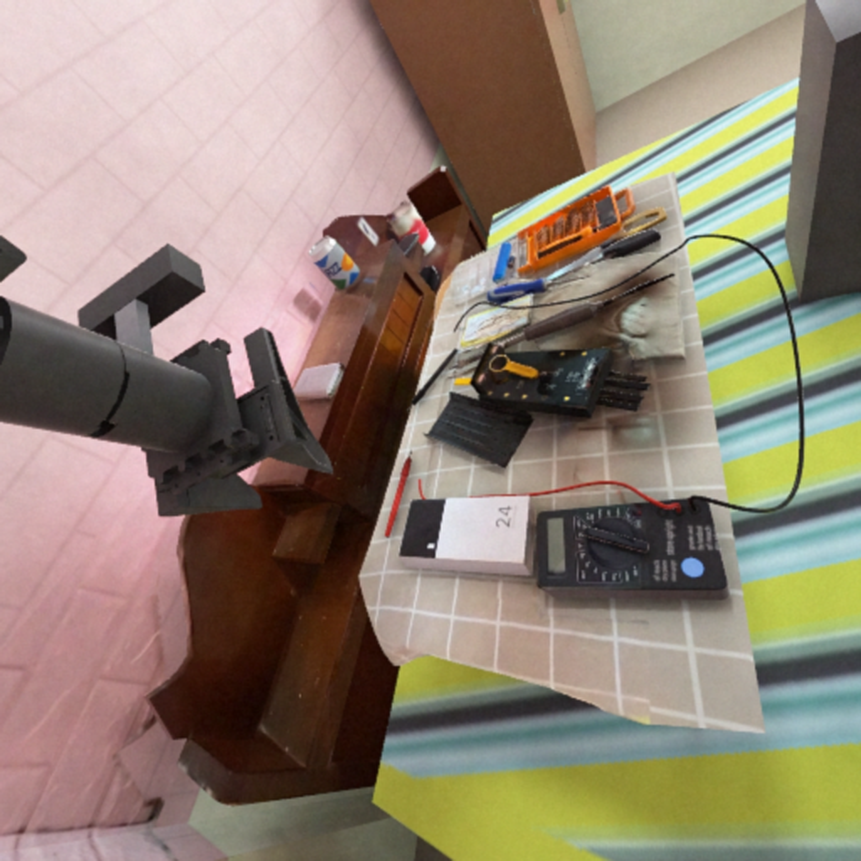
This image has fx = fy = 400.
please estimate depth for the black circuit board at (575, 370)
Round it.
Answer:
roughly 16 inches
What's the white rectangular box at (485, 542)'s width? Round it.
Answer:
roughly 3 inches
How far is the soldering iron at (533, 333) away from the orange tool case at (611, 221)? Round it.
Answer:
roughly 7 inches
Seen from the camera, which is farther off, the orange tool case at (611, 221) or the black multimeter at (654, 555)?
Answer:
the orange tool case
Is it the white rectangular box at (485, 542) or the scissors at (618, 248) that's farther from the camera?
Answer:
the scissors
